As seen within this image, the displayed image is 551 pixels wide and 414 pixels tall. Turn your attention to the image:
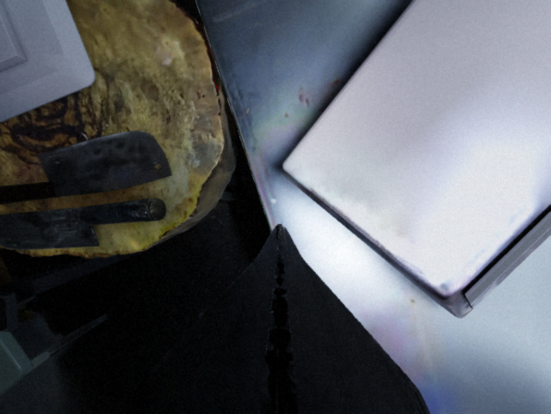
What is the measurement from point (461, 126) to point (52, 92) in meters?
0.63

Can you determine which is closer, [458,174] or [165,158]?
[458,174]

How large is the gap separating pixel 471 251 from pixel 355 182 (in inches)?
6.42

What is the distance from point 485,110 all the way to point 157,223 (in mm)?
513

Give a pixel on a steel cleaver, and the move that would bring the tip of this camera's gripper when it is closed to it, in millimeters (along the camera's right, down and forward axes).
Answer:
(81,167), offset (-361, -88, 215)

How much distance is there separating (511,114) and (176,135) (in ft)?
1.55

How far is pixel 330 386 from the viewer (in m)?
0.03

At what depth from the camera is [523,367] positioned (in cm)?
31.4

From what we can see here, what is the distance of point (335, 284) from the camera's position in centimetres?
32.4

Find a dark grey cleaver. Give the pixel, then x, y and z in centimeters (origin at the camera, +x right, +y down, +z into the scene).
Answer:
(77, 225), at (-37.4, 3.5, 32.3)

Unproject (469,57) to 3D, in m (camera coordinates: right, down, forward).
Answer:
(0.218, -0.168, 0.192)

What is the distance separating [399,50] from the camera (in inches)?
7.70

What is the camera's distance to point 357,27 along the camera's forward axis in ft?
0.94

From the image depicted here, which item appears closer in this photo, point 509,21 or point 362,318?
point 509,21

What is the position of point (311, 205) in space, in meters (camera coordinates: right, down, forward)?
(0.066, -0.002, 0.315)

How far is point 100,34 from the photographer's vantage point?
305 millimetres

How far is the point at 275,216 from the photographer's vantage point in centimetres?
32.1

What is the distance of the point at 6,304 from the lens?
355 millimetres

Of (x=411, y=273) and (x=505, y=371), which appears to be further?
(x=505, y=371)
